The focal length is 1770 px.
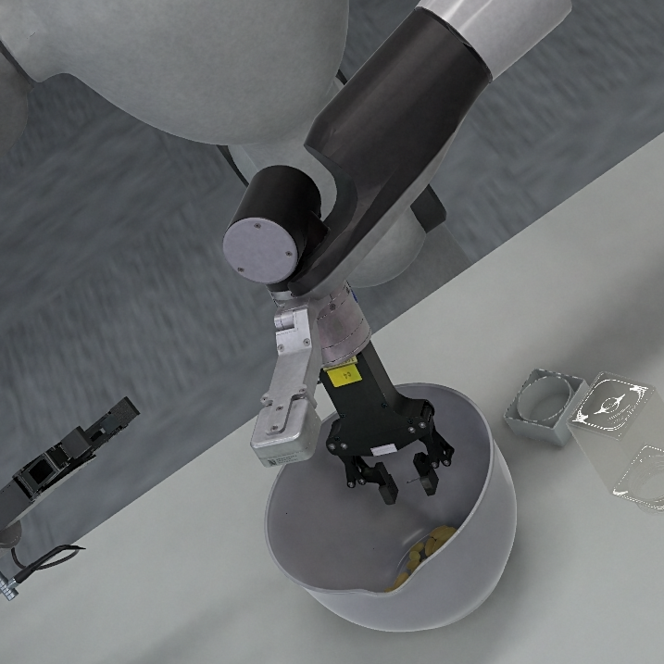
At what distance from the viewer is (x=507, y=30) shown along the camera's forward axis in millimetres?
1307

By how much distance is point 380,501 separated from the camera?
1.548m

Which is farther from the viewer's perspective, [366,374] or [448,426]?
[448,426]

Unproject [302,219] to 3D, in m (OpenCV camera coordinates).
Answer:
(-0.022, -0.083, 1.311)

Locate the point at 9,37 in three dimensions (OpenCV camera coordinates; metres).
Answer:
(-0.275, -0.251, 1.516)

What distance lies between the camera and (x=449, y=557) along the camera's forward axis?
4.466ft

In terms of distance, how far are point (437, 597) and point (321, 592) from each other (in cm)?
9.1

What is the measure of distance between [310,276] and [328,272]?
0.044 ft

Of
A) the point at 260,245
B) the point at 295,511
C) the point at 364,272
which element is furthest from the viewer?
the point at 364,272

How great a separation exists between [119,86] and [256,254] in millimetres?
313

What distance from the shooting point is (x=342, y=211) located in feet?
4.400

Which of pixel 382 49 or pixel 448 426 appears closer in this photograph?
pixel 382 49

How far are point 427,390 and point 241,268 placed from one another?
0.243 m

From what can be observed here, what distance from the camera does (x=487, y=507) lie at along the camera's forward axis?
1.377m

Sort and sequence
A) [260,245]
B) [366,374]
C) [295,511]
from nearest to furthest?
1. [260,245]
2. [366,374]
3. [295,511]

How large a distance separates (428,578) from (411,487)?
0.626 feet

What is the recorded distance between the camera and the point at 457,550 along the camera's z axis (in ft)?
4.469

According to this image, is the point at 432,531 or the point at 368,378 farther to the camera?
the point at 432,531

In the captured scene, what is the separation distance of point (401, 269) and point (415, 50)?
50.9cm

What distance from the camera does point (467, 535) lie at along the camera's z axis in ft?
4.471

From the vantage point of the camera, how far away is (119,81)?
1.535m

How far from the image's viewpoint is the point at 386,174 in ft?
4.279

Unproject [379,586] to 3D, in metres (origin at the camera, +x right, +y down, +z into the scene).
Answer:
(0.041, 0.219, 1.523)
